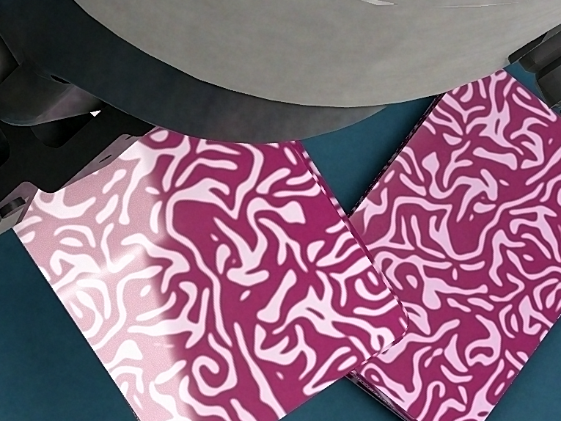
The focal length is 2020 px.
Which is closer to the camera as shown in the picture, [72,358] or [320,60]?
[320,60]

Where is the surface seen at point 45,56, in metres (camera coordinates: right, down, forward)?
(-0.032, -0.021, 0.274)

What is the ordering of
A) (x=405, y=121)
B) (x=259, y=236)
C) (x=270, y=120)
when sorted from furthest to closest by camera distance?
(x=405, y=121)
(x=259, y=236)
(x=270, y=120)

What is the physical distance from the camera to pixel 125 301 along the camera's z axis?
39.4cm

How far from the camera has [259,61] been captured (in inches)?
8.58

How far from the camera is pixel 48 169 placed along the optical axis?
1.081ft

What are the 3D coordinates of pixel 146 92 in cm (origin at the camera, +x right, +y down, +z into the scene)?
(-1.7, -1.5, 26.2)

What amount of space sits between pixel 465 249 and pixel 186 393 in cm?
13.3

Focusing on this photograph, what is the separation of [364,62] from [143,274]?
188 mm

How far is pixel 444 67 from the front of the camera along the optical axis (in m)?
0.22

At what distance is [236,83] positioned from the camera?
227mm

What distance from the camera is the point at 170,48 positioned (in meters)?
0.22

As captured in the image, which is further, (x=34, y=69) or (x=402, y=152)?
(x=402, y=152)

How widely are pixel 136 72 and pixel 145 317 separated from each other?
0.471 feet

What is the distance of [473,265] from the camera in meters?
0.51

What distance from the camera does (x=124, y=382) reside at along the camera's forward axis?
39.1 cm

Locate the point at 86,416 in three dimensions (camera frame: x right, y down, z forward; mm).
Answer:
(-47, 50, 488)

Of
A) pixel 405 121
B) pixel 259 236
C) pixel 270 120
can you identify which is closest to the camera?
pixel 270 120

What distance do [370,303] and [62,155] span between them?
0.10 metres

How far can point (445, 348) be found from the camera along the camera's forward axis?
500 millimetres

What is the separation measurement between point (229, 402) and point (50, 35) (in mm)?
144

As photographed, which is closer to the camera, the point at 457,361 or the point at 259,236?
the point at 259,236
